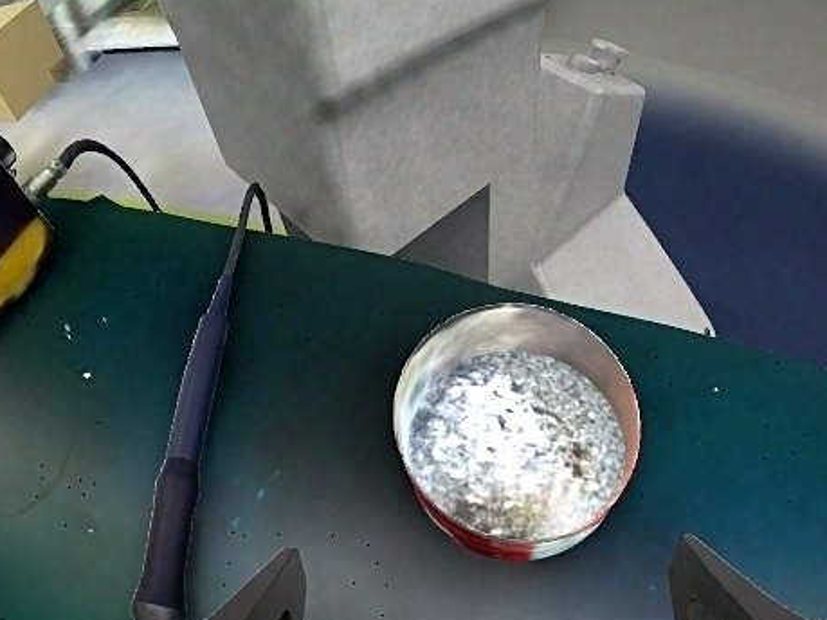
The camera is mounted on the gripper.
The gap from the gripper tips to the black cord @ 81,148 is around 34 cm.
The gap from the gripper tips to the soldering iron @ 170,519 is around 14 cm.
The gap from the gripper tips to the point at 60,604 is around 20 cm.
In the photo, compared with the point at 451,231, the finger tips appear lower.
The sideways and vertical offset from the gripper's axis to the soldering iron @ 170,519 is 12 cm to the left and 4 cm down.
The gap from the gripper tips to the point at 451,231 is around 31 cm.
